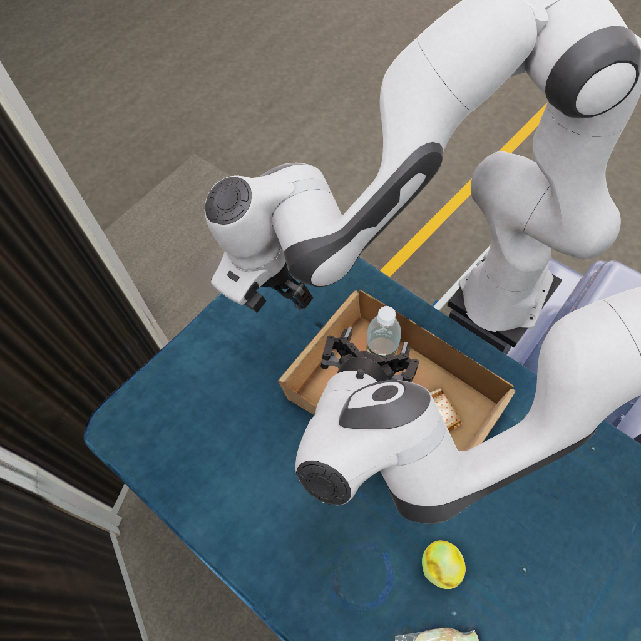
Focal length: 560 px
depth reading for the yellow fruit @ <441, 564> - 0.948 m
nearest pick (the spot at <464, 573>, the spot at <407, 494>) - the spot at <407, 494>
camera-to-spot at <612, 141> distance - 0.784 m
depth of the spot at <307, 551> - 1.034 m
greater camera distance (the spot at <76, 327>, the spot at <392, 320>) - the spot at <76, 327>
